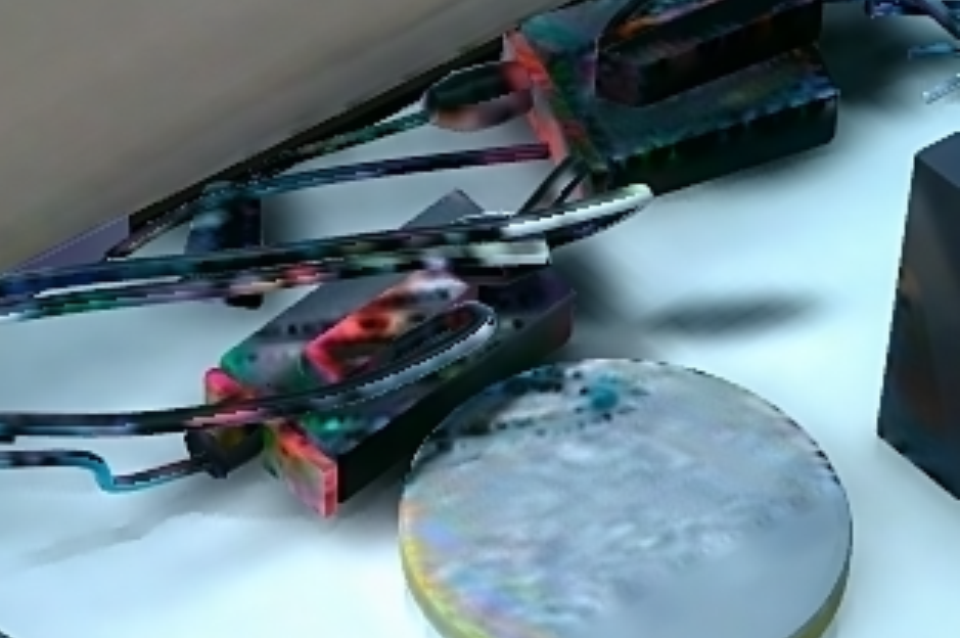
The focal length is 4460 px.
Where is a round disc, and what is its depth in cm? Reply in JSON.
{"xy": [642, 489], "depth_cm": 112.6}
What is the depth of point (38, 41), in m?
1.286
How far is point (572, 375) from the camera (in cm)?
115.5
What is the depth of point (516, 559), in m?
1.110
